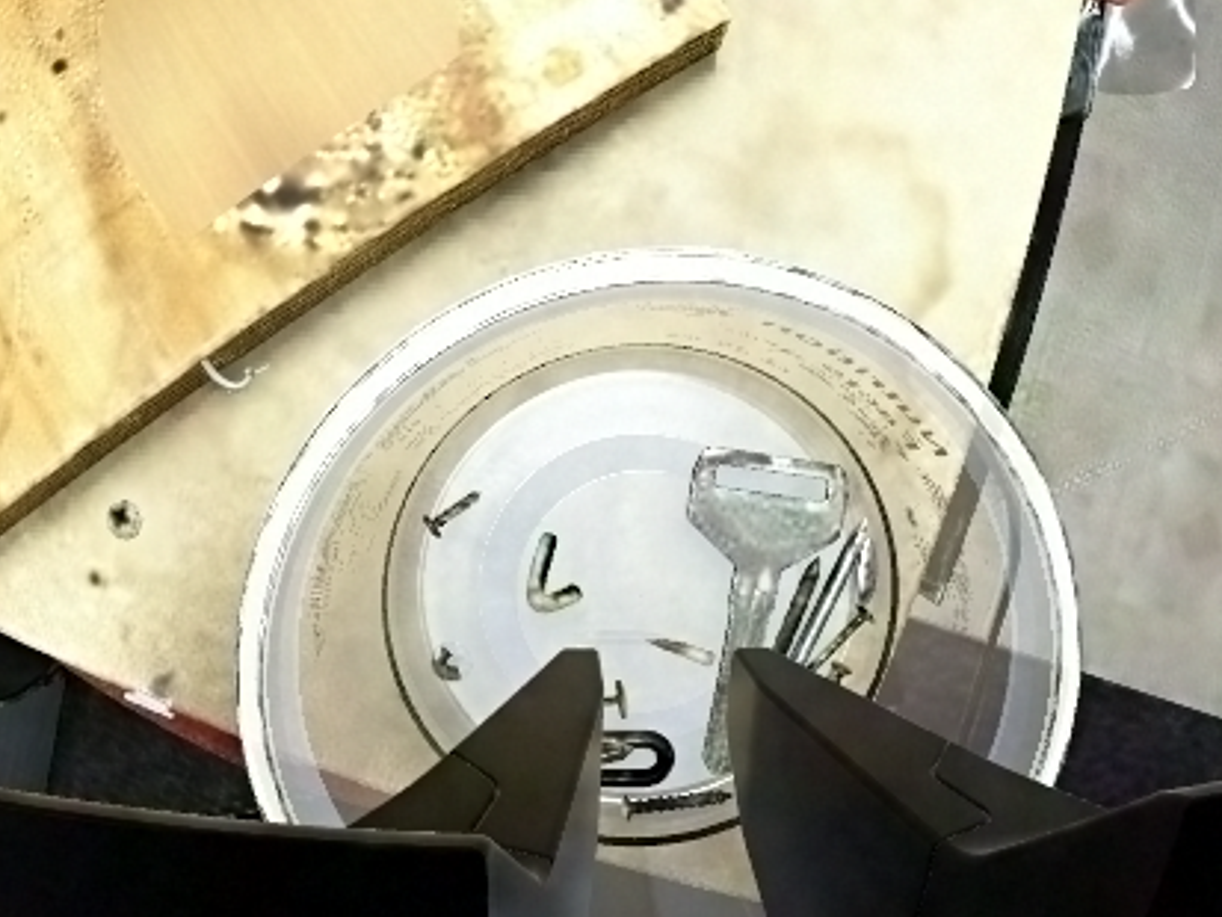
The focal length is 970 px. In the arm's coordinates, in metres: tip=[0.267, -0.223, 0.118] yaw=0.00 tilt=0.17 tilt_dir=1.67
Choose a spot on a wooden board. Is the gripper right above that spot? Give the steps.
Wooden board: at (170, 173)
Going straight down, the gripper lands at: (627, 565)
Offset right in the image ≈ -0.084 m
Offset up in the image ≈ 0.073 m
Image right, in the arm's axes = (cos(yaw), sin(yaw)) = (cos(0.00), sin(0.00)) = (1.000, 0.000)
Image up, in the arm's axes = (-sin(yaw), cos(yaw)) = (0.000, 1.000)
Move = offset right × image right + offset up × image up = -0.084 × (1.000, 0.000) + 0.073 × (0.000, 1.000) = (-0.084, 0.073) m
Target = tip + move = (0.267, -0.223) + (-0.084, 0.073) = (0.183, -0.150) m
Distance to move = √((-0.084)² + 0.073²) = 0.111 m
Lined up (within 0.02 m)? 0.111 ≥ 0.02, so no
